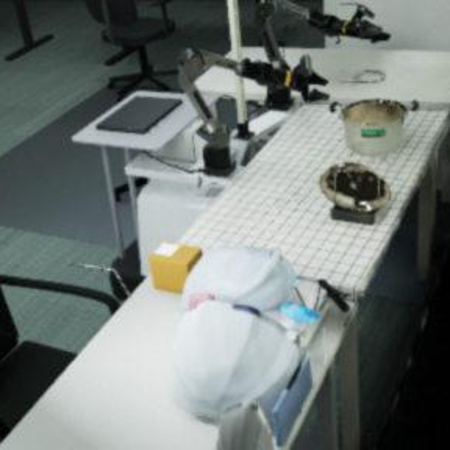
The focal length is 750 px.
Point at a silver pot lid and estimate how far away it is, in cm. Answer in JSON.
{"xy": [357, 172], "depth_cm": 226.8}
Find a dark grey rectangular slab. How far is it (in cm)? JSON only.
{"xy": [144, 108], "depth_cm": 311.9}
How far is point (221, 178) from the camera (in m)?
2.641
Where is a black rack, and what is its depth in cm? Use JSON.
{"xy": [357, 217], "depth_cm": 227.9}
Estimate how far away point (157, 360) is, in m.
1.871
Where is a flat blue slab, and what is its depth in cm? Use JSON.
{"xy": [283, 407], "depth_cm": 155.0}
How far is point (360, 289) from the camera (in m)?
2.016
